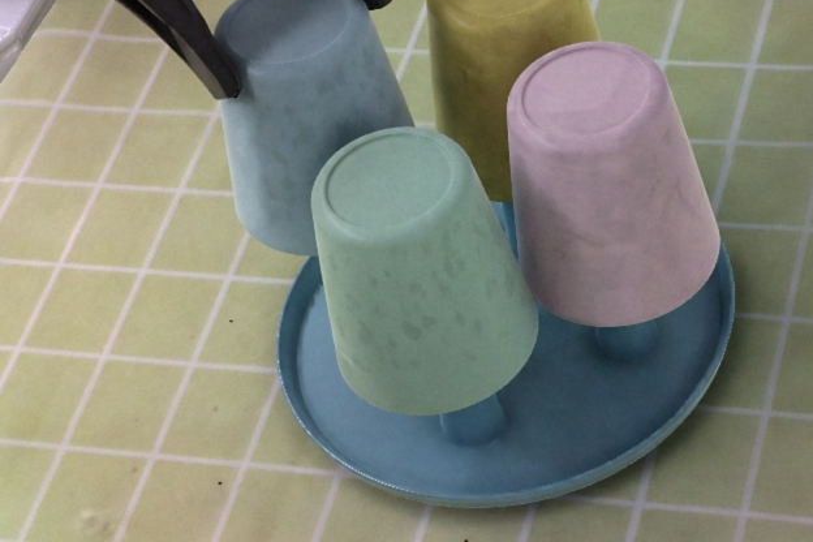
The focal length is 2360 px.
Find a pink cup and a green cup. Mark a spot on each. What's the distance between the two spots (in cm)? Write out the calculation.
Pink cup: at (606, 115), depth ≈ 81.3 cm
Green cup: at (431, 299), depth ≈ 80.7 cm
Difference across the image ≈ 8.7 cm
Depth difference = 81.3 − 80.7 = 0.6 cm
Total distance = √(difference across the image² + depth difference²) = √(8.7² + 0.6²) = 8.7 cm
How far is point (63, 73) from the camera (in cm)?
109.6
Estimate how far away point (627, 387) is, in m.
0.904
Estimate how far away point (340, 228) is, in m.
0.798
